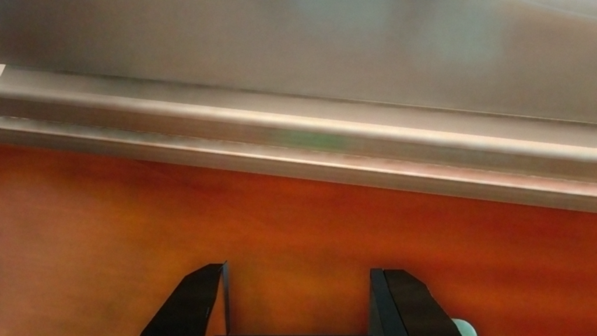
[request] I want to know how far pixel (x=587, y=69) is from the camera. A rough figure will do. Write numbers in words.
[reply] five inches
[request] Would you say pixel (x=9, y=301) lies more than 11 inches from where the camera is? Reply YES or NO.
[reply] NO
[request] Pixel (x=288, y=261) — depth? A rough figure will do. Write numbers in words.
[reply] seven inches
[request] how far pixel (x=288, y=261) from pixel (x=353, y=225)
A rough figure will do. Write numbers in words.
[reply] one inch
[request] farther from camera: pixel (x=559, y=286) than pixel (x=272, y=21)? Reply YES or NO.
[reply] YES
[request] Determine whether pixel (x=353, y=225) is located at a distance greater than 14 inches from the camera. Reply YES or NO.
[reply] NO
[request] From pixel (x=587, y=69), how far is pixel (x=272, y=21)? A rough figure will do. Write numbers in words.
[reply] three inches
